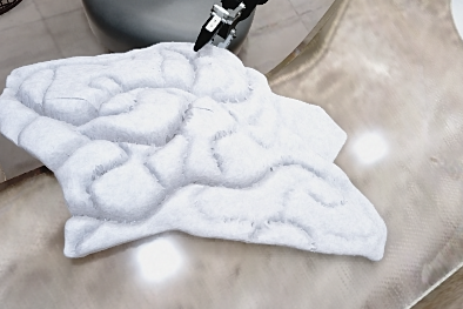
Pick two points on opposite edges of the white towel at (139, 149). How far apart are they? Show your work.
Actual size ~ 41.6 cm
Edge pixels: (20, 148), (338, 153)
Size in the image = sqrt((338 - 20)**2 + (153 - 148)**2) = 318 px
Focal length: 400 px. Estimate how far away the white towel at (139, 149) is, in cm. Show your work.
Depth = focal length * actual size / size in the image = 400 * 41.6 / 318 = 52.3 cm
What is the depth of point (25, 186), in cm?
49.4
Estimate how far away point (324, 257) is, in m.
0.566
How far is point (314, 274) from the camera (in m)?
0.555
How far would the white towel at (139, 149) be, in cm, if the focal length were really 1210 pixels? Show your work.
Depth = focal length * actual size / size in the image = 1210 * 41.6 / 318 = 158.3 cm
